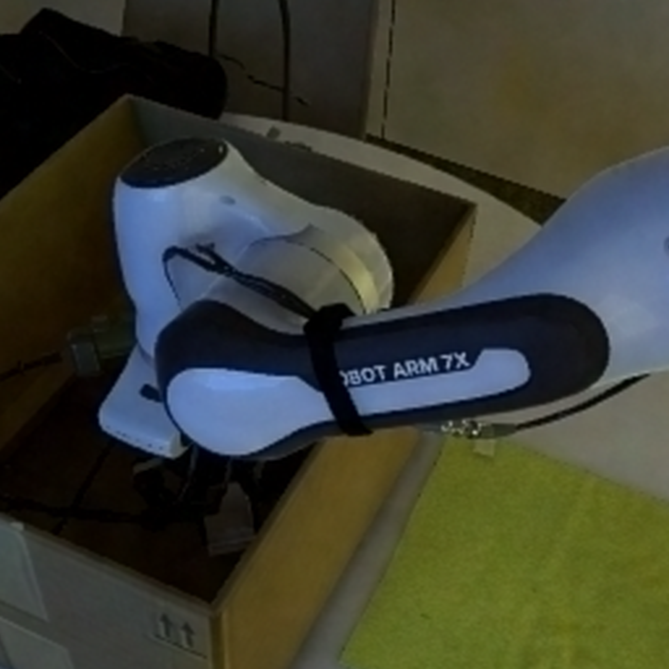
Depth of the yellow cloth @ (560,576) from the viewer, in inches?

34.4 inches

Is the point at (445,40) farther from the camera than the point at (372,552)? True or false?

true

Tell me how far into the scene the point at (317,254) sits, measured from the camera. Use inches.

22.7 inches

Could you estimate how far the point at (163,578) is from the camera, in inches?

33.4 inches

